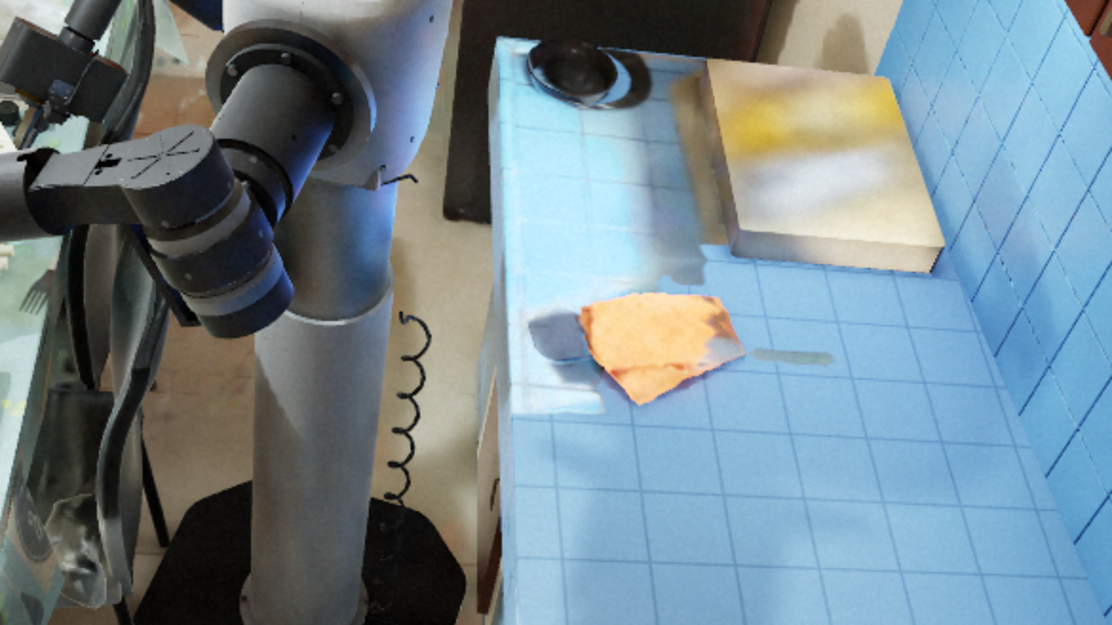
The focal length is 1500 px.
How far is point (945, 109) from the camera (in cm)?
232.9
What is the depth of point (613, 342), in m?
2.021
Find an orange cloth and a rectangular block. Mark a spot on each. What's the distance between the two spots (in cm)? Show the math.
Orange cloth: pixel (690, 344), depth ≈ 205.3 cm
Rectangular block: pixel (772, 151), depth ≈ 230.7 cm
Gap across the image ≈ 33.6 cm
Depth gap = 230.7 - 205.3 = 25.4 cm
Total distance = √(gap across the image² + depth gap²) = √(33.6² + 25.4²) = 42.1 cm
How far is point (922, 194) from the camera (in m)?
2.305
